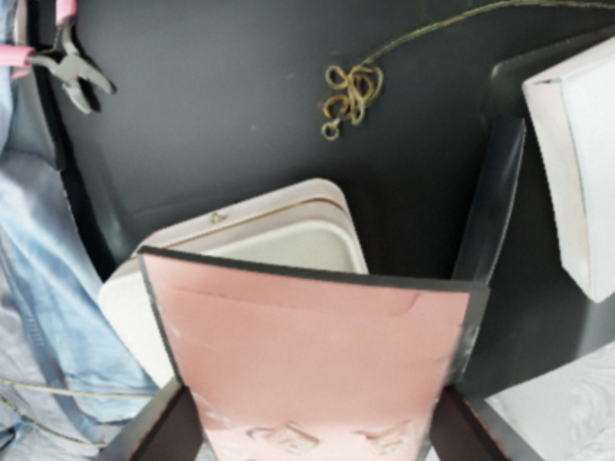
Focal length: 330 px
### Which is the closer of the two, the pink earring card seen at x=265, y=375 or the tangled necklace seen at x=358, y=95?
The pink earring card

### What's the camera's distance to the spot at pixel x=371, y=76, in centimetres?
Around 11.5 centimetres

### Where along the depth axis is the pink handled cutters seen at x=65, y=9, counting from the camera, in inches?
Around 3.6 inches

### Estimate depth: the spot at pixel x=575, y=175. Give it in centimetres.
Around 10.0 centimetres

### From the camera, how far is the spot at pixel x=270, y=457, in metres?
Around 0.100 metres

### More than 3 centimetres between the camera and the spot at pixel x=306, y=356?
Yes

